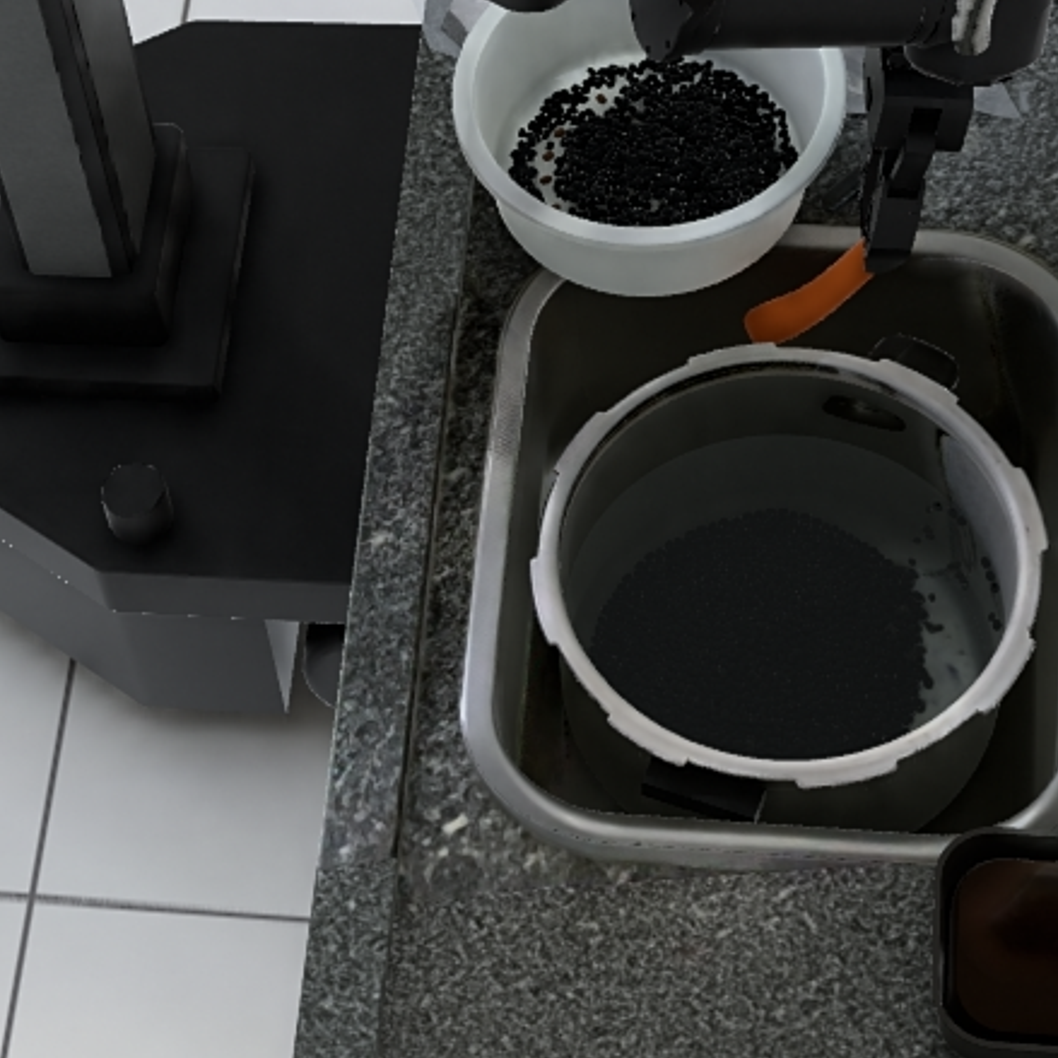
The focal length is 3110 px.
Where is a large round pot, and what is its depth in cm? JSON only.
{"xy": [767, 632], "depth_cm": 201.2}
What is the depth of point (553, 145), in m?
2.11
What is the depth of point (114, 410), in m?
2.63
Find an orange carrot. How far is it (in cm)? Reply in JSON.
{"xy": [808, 312], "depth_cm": 203.4}
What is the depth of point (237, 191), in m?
2.69
